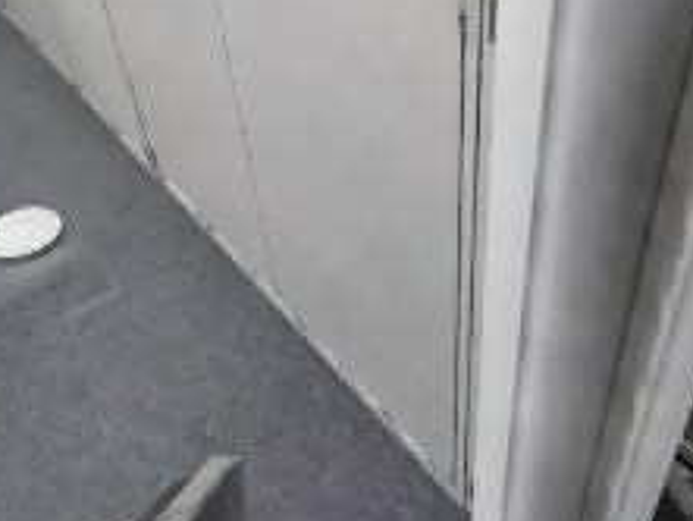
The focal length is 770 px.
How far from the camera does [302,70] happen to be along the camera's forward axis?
1.166 meters

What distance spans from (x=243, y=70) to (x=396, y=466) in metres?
0.797

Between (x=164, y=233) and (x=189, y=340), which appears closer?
(x=189, y=340)

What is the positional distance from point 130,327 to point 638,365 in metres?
1.817

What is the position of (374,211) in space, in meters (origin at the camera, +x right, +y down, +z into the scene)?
(0.047, -0.075, 1.176)

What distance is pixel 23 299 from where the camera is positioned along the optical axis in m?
1.954

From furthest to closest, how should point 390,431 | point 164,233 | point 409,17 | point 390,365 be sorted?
point 164,233 → point 390,431 → point 390,365 → point 409,17

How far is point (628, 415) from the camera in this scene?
0.129 m

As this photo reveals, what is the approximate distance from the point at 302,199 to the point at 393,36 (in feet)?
1.749

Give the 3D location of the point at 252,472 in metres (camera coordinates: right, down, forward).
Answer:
(-0.174, 0.409, 1.543)

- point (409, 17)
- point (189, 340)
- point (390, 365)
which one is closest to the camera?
point (409, 17)

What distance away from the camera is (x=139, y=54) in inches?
73.15

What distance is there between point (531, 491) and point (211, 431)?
4.952 feet

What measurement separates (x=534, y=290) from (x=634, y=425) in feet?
0.091

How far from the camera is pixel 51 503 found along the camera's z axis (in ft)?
5.065

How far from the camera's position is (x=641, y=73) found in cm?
9.8

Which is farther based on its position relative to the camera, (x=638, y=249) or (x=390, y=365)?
(x=390, y=365)

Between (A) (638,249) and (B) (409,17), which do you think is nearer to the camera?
(A) (638,249)

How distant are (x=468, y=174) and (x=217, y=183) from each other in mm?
993

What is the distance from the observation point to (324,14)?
103.2 centimetres

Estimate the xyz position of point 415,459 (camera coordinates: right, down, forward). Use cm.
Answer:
(14.1, 39.2, 152.1)

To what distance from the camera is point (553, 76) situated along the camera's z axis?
0.332 feet

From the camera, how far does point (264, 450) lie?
1.576 meters
